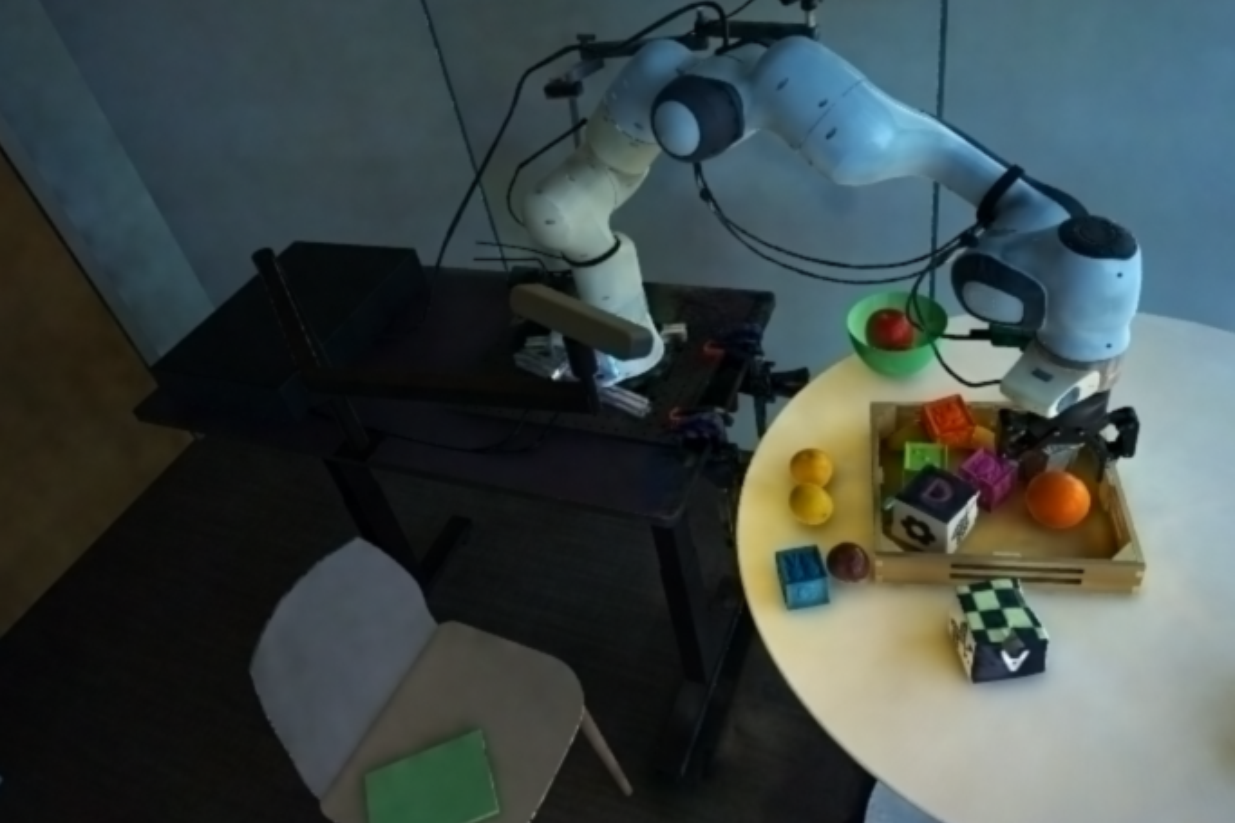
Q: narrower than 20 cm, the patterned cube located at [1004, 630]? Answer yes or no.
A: yes
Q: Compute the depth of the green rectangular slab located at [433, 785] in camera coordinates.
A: ~171.8 cm
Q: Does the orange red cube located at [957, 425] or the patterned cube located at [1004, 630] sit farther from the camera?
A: the orange red cube
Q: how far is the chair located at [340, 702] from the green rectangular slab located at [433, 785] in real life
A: ~24.9 cm
